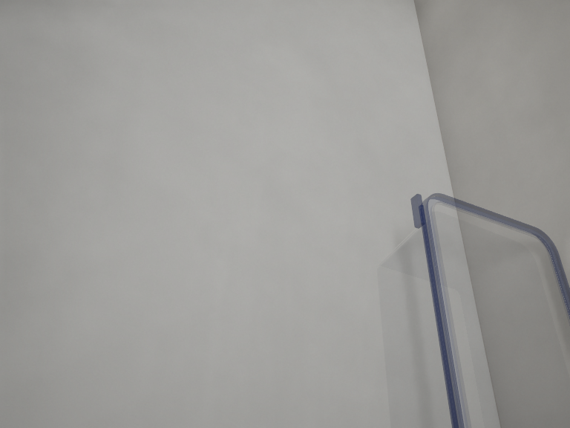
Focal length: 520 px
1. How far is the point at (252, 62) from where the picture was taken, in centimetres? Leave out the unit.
41.9
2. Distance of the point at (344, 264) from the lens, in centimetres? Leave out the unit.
35.8
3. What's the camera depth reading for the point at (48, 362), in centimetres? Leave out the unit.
23.7
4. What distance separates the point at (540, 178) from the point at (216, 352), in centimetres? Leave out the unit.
26.9
